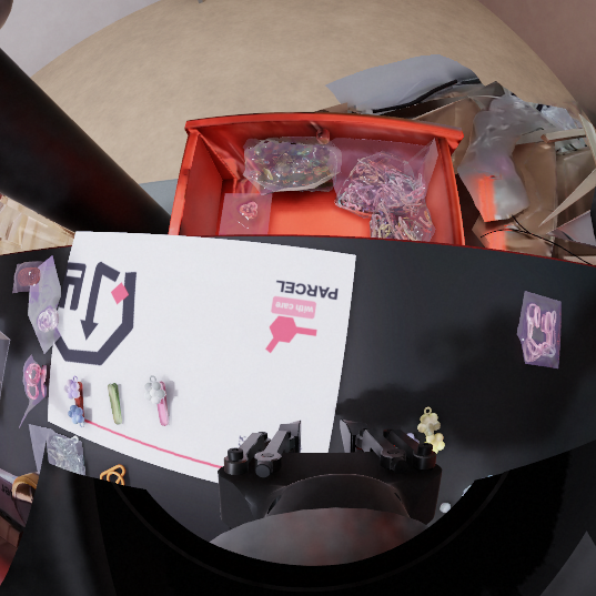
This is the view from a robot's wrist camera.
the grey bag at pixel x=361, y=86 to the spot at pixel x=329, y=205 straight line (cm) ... 56.7
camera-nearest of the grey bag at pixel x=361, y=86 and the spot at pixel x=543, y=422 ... spot at pixel x=543, y=422
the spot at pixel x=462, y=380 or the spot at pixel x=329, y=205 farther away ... spot at pixel x=329, y=205
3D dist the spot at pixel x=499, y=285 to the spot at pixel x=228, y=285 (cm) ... 27.9
